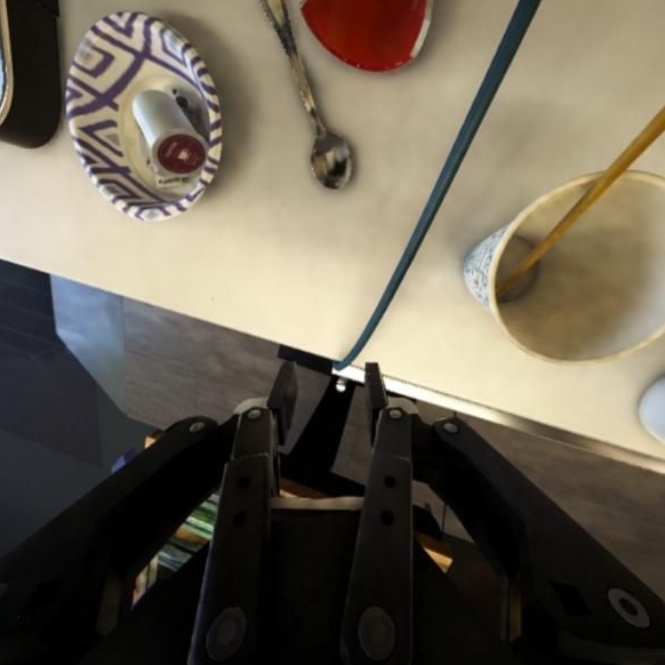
**Question:** Estimate the distance between the camera and the coffee pod at [166, 135]. Report lengths in cm.
**Answer:** 21.4 centimeters.

**Question:** Depth comparison between the light brown stick at [642, 139] and the patterned paper bowl at [113, 47]: which is farther?
**Answer:** The patterned paper bowl.

**Question:** From where the camera is, is the spot at pixel [87, 150] the more distant one compared to the large red mug shard at [367, 31]?
**Answer:** Yes.

